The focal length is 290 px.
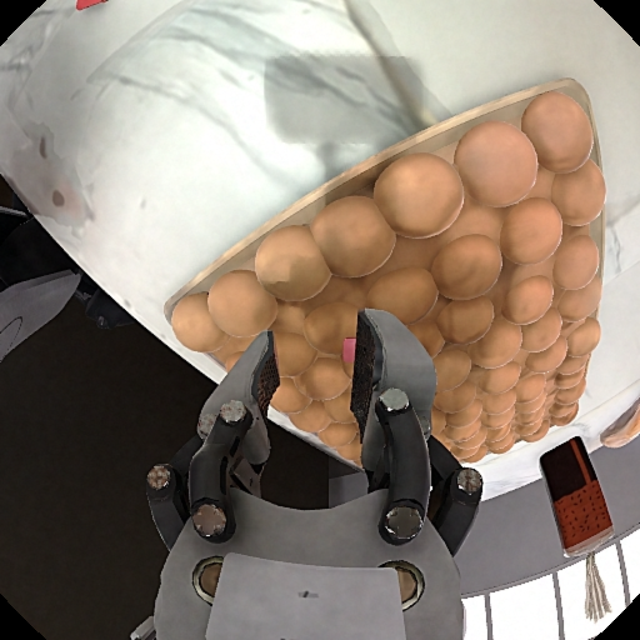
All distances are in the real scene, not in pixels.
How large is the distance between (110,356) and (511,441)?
3.654ft

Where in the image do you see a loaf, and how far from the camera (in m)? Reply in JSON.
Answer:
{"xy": [565, 468], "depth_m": 0.378}

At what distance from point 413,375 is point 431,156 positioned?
0.11 meters

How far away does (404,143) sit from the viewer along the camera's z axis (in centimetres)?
12.0

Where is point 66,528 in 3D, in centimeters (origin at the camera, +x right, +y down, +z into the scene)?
(-68.3, 56.2, 41.7)

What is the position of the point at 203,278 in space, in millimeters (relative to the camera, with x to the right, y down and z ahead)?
(-75, -27, 174)

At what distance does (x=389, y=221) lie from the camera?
140 millimetres

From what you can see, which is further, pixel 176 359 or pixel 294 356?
pixel 176 359

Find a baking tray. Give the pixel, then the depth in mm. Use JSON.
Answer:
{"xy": [359, 181], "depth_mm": 138}

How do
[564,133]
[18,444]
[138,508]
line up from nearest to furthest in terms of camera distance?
[564,133] → [18,444] → [138,508]

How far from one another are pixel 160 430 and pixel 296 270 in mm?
998

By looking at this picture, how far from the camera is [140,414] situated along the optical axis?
2.717 feet

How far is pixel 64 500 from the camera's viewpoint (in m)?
0.46

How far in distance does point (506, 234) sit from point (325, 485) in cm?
171.2

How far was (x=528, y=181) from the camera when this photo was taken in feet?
0.36

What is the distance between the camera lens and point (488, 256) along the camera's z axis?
0.475 feet

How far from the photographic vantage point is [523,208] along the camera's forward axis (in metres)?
0.13

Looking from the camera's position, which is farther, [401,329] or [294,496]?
[294,496]

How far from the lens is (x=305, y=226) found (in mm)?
156
